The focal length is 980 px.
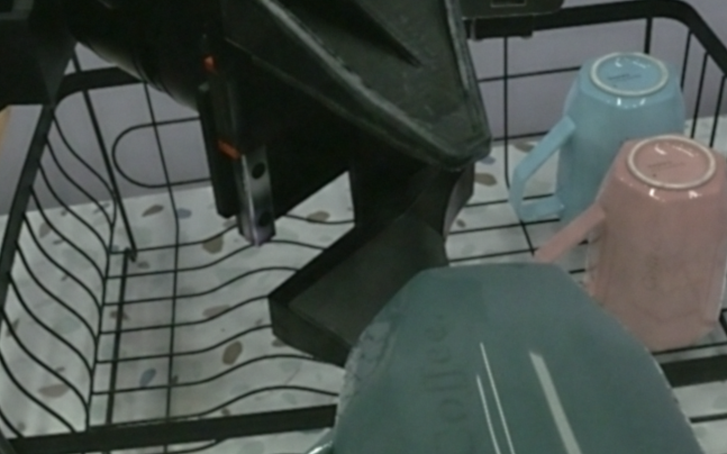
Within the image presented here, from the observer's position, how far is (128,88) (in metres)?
0.765

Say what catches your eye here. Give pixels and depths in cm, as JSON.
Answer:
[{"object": "pink cup", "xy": [687, 198], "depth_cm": 53.1}]

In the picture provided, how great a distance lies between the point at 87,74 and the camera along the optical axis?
0.644 m

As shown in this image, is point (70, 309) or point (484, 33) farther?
point (70, 309)

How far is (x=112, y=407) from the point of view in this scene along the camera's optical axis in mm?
597

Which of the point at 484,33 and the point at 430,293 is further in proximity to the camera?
the point at 484,33

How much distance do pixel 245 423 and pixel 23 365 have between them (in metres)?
0.302

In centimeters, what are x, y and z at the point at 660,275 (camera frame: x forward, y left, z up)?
(55.6, -16.6, -2.7)

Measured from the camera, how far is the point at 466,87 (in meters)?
0.231

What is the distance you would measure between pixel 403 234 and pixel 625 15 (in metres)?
0.394

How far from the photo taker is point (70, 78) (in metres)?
0.642

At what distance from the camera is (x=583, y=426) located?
0.178m

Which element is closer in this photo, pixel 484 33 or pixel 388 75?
pixel 388 75

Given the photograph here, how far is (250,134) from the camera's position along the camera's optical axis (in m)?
0.281

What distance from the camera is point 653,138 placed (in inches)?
22.27

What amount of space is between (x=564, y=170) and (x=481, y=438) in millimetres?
498

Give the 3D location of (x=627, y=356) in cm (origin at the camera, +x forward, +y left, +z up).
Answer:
(19.7, -5.3, -2.6)

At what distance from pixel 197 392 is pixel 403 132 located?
445 mm
